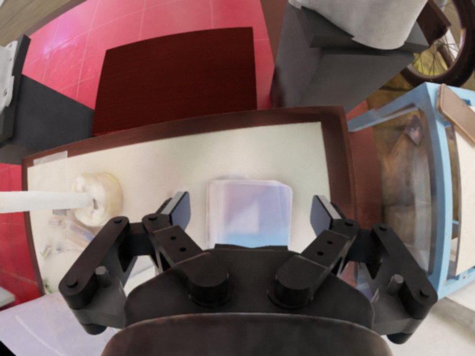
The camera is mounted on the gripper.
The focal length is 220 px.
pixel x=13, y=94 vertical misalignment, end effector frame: up 5 inches
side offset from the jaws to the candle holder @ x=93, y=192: left 6 inches
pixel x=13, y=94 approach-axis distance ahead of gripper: 3 inches
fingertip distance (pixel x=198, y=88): 14 inches
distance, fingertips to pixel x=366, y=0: 8 inches
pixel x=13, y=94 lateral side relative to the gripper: left
